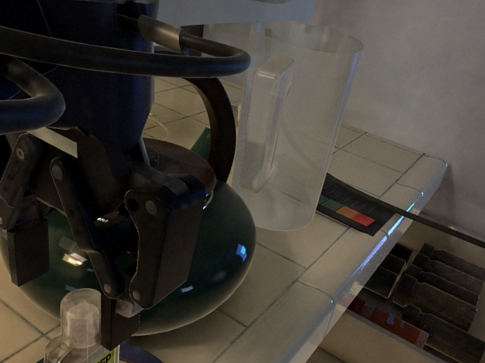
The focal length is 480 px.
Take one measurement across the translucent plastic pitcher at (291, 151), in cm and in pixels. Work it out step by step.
Real size ≈ 23.6 cm
Edge pixels: (281, 231), (308, 24)
Apparent size = √((308 - 281)² + (231 - 24)²) = 209 px
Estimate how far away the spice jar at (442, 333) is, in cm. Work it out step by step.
Real size ≈ 4.2 cm
Edge pixels: (435, 349), (448, 322)
Apparent size = √((448 - 435)² + (349 - 322)²) = 30 px
Depth = focal length × real size / apparent size = 480 × 4.2 / 30 = 67.2 cm
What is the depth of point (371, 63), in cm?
87.1
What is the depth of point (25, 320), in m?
0.370
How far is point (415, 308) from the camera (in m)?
0.686
